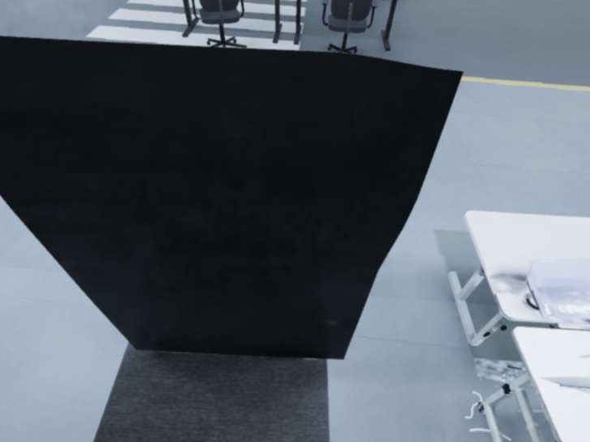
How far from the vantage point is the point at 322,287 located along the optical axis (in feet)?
2.89

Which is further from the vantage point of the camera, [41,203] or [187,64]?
[41,203]

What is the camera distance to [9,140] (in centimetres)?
59.1

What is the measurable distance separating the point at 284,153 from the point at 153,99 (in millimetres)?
226

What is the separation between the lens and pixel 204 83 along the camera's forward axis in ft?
1.69

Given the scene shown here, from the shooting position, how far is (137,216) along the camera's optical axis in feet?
2.31

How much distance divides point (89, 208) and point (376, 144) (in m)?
0.59

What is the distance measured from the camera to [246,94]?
20.62 inches

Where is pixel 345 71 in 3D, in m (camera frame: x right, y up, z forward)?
(0.075, 0.223, 0.498)

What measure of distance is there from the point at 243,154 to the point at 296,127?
0.351 ft

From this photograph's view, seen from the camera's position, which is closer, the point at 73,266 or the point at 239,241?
the point at 239,241

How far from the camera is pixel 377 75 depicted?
0.49 m

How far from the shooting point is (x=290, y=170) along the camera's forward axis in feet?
1.99

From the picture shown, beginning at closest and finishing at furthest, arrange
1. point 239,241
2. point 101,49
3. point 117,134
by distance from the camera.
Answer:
point 101,49, point 117,134, point 239,241

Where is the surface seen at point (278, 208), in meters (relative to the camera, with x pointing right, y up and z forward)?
(-0.033, 0.024, 0.667)

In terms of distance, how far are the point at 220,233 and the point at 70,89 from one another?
36.1 centimetres

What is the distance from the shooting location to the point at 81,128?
57.1 cm

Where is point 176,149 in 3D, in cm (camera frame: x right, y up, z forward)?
(-20.7, 12.6, 58.6)

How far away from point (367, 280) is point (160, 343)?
0.79 metres

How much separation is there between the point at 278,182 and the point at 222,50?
0.23 meters

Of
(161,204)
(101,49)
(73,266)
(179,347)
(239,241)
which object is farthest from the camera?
(179,347)

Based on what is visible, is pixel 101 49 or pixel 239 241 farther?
pixel 239 241

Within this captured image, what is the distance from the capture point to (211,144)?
0.58 m
